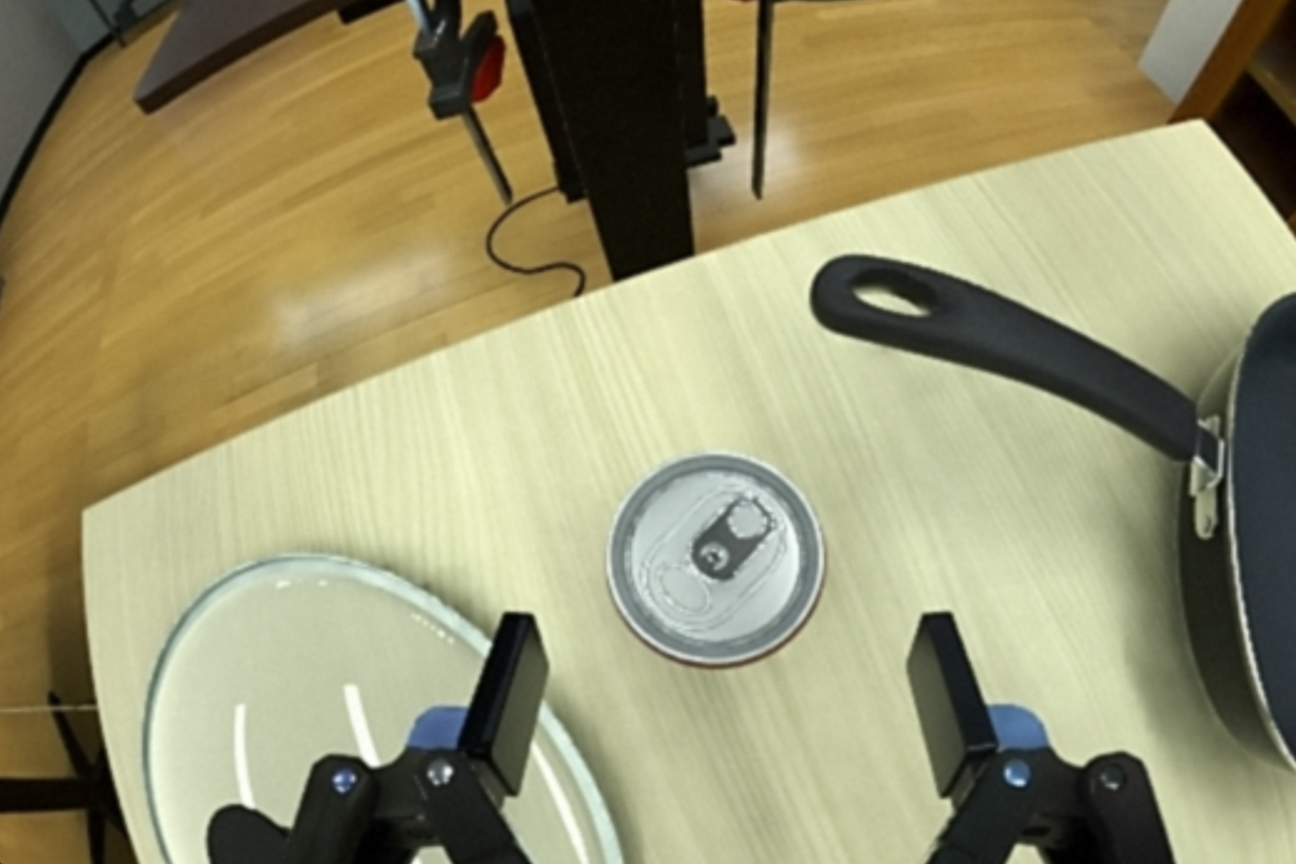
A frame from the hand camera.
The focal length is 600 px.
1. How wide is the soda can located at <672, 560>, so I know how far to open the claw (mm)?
53mm.
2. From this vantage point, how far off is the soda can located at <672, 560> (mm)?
143mm.
